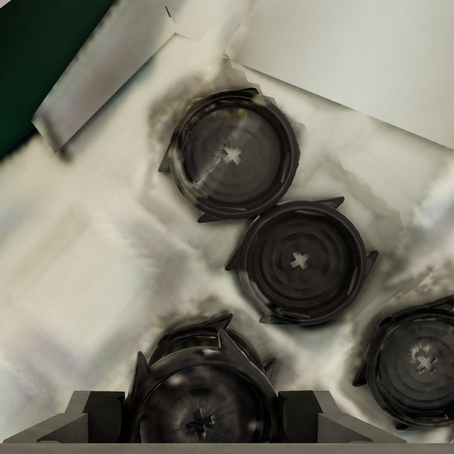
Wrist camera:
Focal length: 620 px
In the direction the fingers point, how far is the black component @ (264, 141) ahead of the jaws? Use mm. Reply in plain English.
Along where the gripper points, the separation between its tips and the black component @ (264, 141) is 52 mm.
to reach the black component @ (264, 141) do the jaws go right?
Yep
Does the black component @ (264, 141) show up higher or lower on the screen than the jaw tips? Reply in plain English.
The black component @ (264, 141) is higher in the photo.
